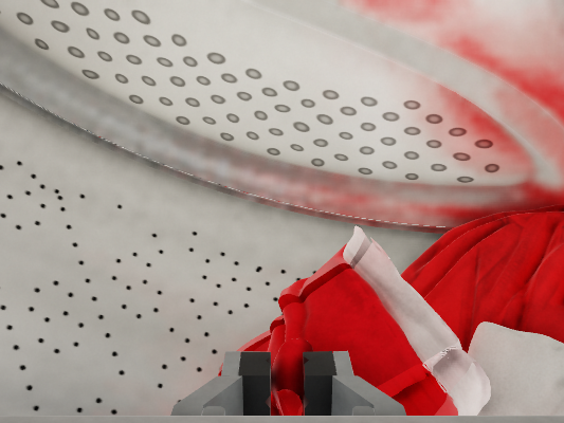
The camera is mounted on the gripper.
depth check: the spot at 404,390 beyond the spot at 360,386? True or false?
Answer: True
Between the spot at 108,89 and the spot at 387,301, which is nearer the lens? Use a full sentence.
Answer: Looking at the spot at 387,301 and the spot at 108,89, the camera sits closer to the spot at 387,301.
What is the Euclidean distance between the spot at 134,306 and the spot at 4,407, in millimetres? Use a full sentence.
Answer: The spot at 4,407 lies at a distance from the spot at 134,306 of about 78 millimetres.
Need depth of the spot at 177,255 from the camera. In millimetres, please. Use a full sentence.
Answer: The spot at 177,255 lies at roughly 338 millimetres from the camera.
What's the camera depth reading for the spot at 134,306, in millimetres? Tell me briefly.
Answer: The scene depth at the spot at 134,306 is 320 millimetres.
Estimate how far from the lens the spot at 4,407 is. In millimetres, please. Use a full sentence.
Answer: From the viewpoint of this photo, the spot at 4,407 is 280 millimetres away.
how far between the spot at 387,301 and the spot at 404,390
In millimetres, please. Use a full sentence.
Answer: The spot at 404,390 lies at a distance from the spot at 387,301 of about 33 millimetres.
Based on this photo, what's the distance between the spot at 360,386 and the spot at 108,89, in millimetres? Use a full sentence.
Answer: The straight-line distance between the spot at 360,386 and the spot at 108,89 is 224 millimetres.
